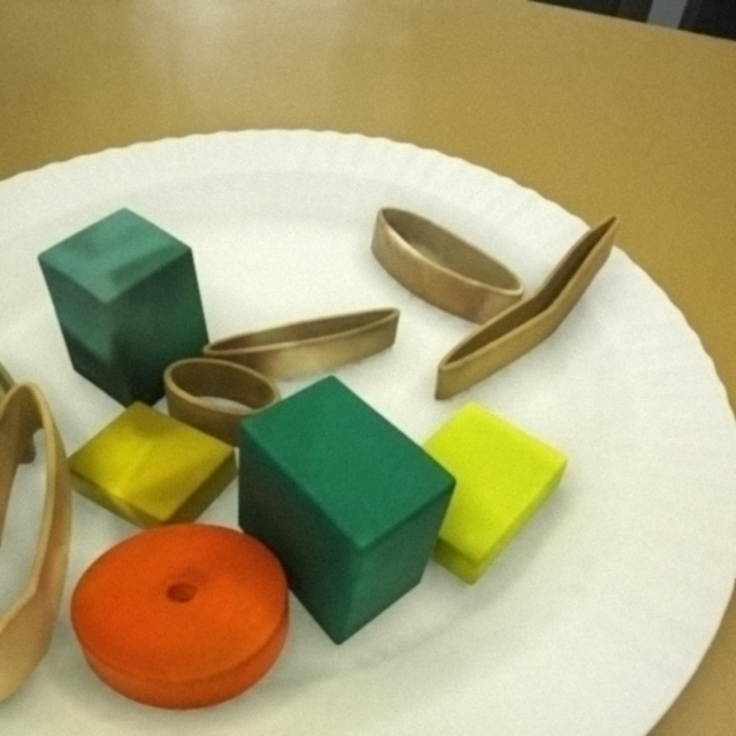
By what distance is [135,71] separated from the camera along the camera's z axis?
32.5 cm

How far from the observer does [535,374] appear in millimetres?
191

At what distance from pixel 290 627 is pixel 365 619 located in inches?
0.59

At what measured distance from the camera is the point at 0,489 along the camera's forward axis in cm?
13.6

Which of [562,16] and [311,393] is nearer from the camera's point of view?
[311,393]

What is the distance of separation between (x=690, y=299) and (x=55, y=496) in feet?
0.635

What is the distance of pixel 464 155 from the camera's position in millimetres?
287

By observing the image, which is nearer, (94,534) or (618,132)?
(94,534)

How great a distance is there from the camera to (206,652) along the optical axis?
11.3cm

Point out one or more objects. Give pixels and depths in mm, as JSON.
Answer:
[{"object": "green block", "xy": [363, 539], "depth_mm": 111}, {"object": "orange disc", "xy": [140, 599], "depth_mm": 120}, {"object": "yellow block", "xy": [136, 468], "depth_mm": 145}, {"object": "rubber band", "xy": [38, 612], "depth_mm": 114}]

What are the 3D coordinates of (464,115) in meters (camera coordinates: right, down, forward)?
(0.043, -0.114, 0.316)

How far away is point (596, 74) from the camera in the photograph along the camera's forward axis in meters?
0.365

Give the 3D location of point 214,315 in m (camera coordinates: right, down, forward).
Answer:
(-0.044, -0.015, 0.199)

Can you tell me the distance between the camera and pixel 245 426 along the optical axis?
12.7 cm

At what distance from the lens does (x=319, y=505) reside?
0.116 meters

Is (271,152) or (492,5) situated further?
(492,5)

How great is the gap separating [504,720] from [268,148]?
198 millimetres

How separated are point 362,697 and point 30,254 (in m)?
0.156
